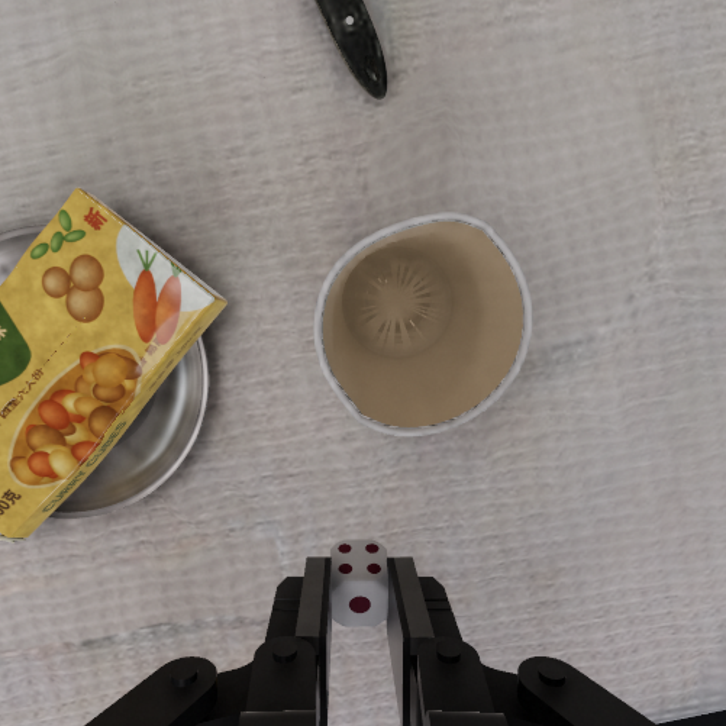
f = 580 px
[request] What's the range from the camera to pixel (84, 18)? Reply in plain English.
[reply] In camera coordinates, pixel (84, 18) has a depth of 246 millimetres.
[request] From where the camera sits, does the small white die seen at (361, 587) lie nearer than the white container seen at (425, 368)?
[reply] yes
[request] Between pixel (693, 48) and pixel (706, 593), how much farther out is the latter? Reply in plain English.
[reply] Compared with pixel (693, 48), pixel (706, 593) is farther from the lens by 55 millimetres.
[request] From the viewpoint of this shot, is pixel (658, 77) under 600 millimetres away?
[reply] yes
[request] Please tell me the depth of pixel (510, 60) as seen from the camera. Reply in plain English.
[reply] The distance between the lens and pixel (510, 60) is 258 millimetres.
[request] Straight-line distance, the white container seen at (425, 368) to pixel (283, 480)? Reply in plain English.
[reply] The actual distance between the white container seen at (425, 368) and pixel (283, 480) is close to 95 millimetres.
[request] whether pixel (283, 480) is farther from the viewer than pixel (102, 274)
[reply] yes
